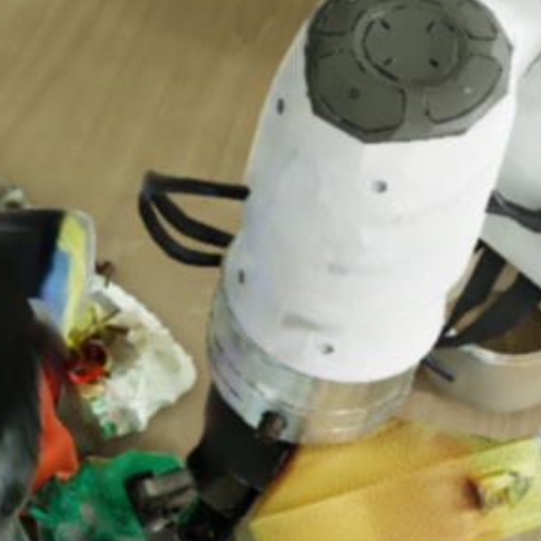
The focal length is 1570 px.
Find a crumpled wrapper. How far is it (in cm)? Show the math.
Pixel: (118, 357)
Edges: (70, 329), (147, 422)
Span in the image = √((147 - 70)² + (422 - 329)²) = 121 px
Actual span ≈ 6.3 cm
Depth = focal length · actual span / span in the image = 1570 · 6.3 / 121 = 81.7 cm
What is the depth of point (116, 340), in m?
0.82
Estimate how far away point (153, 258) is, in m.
0.90
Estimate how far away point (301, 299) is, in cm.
56.3
